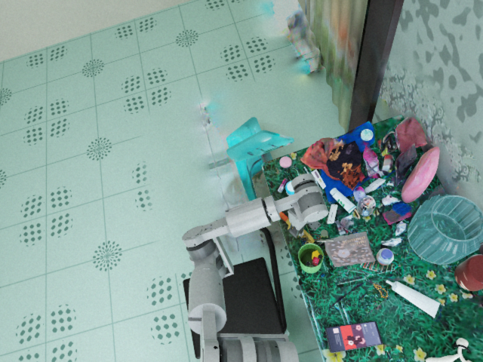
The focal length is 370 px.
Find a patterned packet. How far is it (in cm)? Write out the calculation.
Pixel: (356, 244)
Opposite edges: (327, 253), (370, 246)
Size in pixels = sqrt((370 - 327)^2 + (253 - 246)^2) = 44 px
Actual size: about 14.9 cm
Distance = focal length * actual size / size in pixels = 370 * 14.9 / 44 = 125.3 cm
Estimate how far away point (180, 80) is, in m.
2.759
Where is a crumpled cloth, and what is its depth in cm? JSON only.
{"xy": [314, 156], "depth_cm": 144.9}
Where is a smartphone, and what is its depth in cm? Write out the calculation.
Pixel: (362, 335)
Opposite edges: (326, 340), (379, 331)
Size in pixels = sqrt((379 - 326)^2 + (340 - 331)^2) = 54 px
Actual size: about 16.7 cm
Distance = focal length * actual size / size in pixels = 370 * 16.7 / 54 = 114.4 cm
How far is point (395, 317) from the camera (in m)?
1.178
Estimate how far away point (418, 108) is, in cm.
135.3
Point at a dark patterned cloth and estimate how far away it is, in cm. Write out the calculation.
Pixel: (348, 159)
Opposite edges: (329, 173), (360, 161)
Size in pixels = sqrt((360 - 329)^2 + (173 - 161)^2) = 33 px
Actual size: about 12.5 cm
Distance = focal length * actual size / size in pixels = 370 * 12.5 / 33 = 140.2 cm
